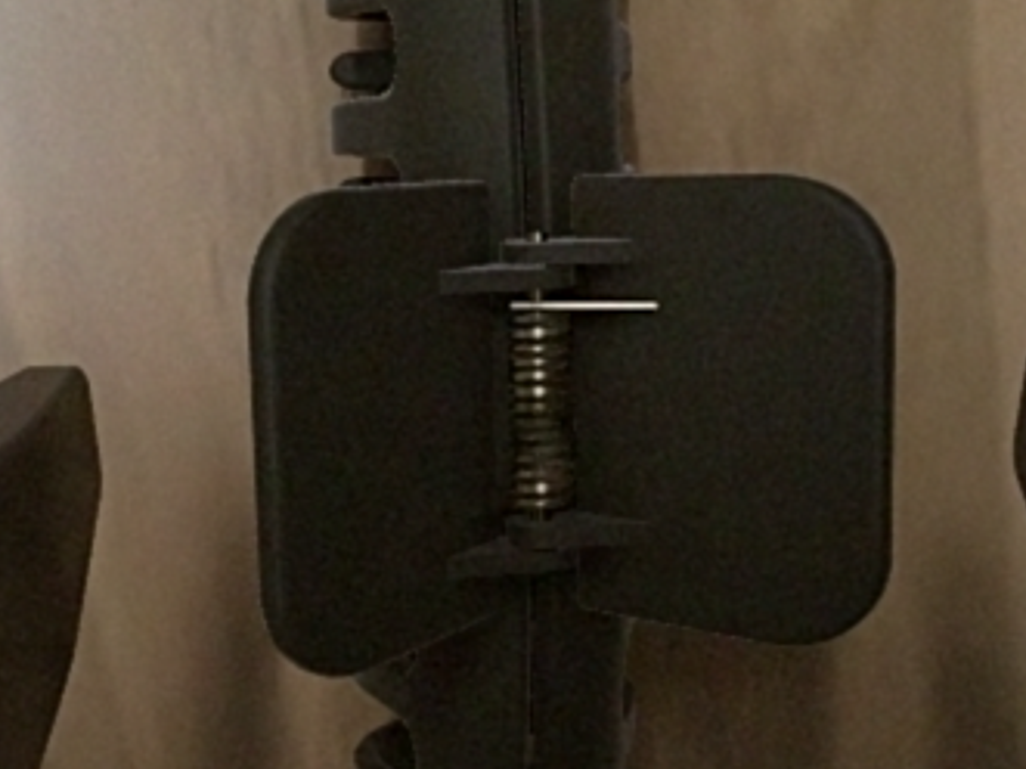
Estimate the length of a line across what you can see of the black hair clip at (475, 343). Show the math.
Actual size: about 4.3 cm
Edge pixels: (248, 354), (895, 325)
Size in pixels = sqrt((895 - 248)^2 + (354 - 325)^2) = 648 px
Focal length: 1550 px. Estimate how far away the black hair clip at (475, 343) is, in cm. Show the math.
Depth = focal length * actual size / size in pixels = 1550 * 4.3 / 648 = 10.3 cm
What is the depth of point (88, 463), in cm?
10.9
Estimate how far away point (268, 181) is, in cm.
15.3
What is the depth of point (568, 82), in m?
0.12
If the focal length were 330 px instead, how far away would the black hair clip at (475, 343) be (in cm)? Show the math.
Depth = focal length * actual size / size in pixels = 330 * 4.3 / 648 = 2.2 cm
